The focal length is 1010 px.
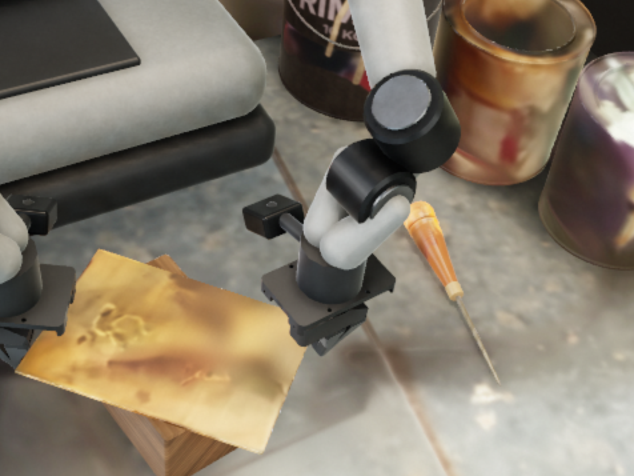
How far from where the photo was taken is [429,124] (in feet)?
2.442

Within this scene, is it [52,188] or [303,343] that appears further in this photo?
[52,188]

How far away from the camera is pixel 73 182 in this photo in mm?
1016

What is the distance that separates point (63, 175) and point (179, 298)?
0.183 meters

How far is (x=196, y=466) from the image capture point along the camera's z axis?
909 mm

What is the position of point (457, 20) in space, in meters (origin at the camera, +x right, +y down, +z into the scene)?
(0.159, -0.245, 1.148)

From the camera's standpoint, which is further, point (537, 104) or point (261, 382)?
point (537, 104)

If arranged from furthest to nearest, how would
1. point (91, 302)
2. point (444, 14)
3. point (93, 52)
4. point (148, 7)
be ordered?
point (444, 14), point (148, 7), point (93, 52), point (91, 302)

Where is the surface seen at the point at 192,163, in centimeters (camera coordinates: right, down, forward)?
(-13.2, -7.9, 107.4)

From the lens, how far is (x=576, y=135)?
109.1cm

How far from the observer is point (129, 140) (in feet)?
3.337

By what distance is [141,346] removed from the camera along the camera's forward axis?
90.6 centimetres

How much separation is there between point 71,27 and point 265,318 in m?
0.356

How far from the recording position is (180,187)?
1.090 meters

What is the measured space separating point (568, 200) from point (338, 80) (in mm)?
320

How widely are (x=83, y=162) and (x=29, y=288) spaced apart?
0.251 meters

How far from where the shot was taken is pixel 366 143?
2.610 ft
